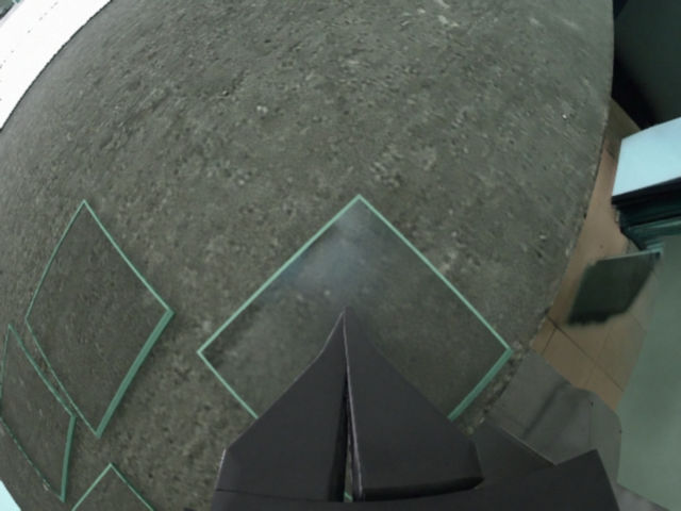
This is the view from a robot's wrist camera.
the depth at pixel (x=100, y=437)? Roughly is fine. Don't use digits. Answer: eleven centimetres
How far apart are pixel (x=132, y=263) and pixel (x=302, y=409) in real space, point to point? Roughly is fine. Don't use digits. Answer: twelve centimetres
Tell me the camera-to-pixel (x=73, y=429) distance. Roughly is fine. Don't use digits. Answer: eleven centimetres
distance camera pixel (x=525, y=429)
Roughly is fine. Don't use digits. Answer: fifty-three centimetres
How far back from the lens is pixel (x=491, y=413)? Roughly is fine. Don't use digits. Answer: fifty-four centimetres
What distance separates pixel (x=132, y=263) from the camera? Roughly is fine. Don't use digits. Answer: twelve centimetres
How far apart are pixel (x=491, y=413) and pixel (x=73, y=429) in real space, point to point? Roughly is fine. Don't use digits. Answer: seventy-one centimetres
